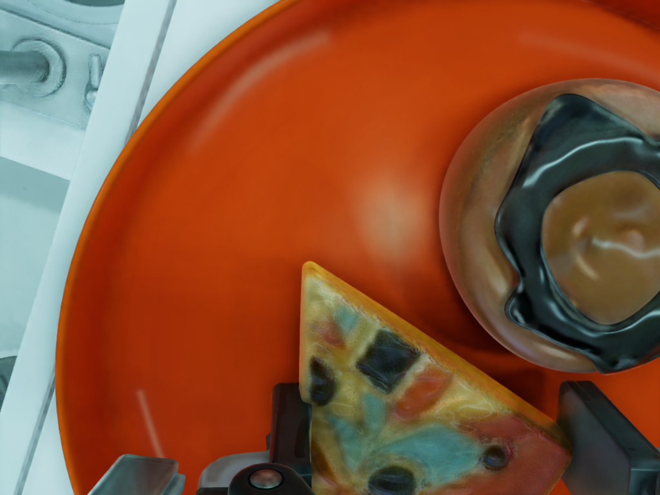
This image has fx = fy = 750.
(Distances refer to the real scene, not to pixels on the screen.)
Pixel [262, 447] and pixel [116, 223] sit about 6.2 cm from each other.
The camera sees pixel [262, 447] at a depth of 17.4 cm.
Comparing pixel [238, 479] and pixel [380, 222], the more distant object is pixel [380, 222].
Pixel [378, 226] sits 16.4 cm from the camera.
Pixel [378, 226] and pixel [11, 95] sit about 41.6 cm from each other.
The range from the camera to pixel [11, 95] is 49.9 cm.
